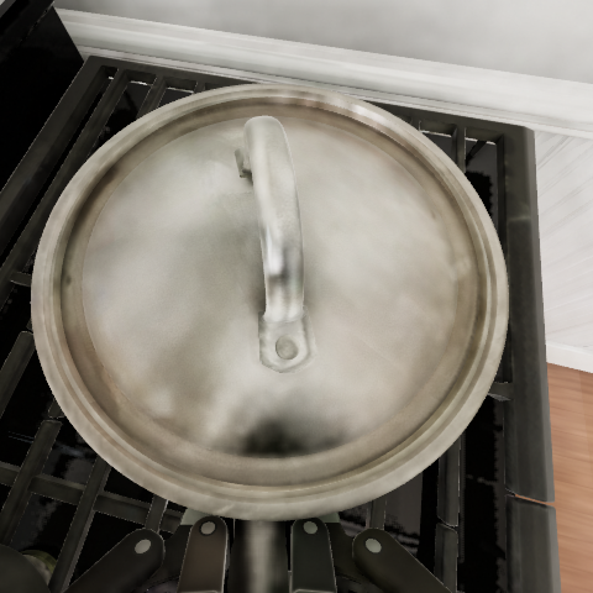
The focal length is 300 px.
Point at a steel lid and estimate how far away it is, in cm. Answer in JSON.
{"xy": [302, 356], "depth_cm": 10.4}
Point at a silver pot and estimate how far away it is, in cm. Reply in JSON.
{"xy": [435, 421], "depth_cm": 10.4}
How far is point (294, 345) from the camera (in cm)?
10.4
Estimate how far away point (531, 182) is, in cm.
30.9
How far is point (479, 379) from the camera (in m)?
0.106
